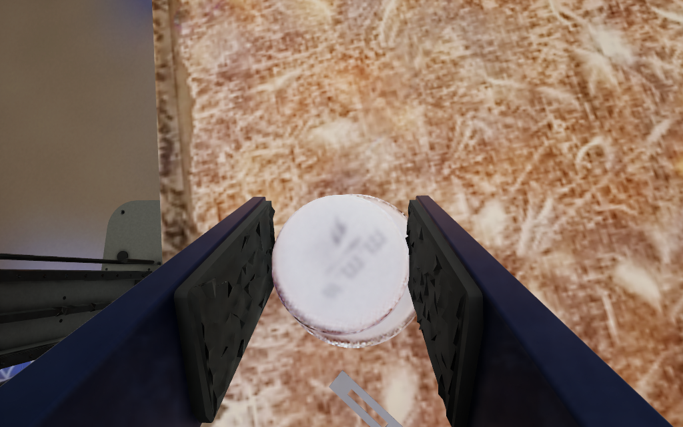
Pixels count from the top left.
Depth of the spot at pixel column 265, row 278 from the viewer?
Options: 0.039 m | 0.084 m

0.084 m

From the camera, how far is the flat grey slotted strip at column 341, row 390?
Options: 0.218 m | 0.143 m

0.143 m

So how far away from us is the spot at pixel column 240, row 275 in this picture?
Options: 0.224 m | 0.410 m | 0.122 m | 0.066 m

0.066 m

Guess how far the short whitish cylinder at column 322, row 277 is from the lens.
Options: 0.091 m | 0.312 m | 0.207 m | 0.137 m

0.091 m

The short whitish cylinder at column 322, row 277 is how far from the flat grey slotted strip at column 341, row 390?
Options: 0.051 m | 0.080 m | 0.032 m | 0.020 m

0.080 m

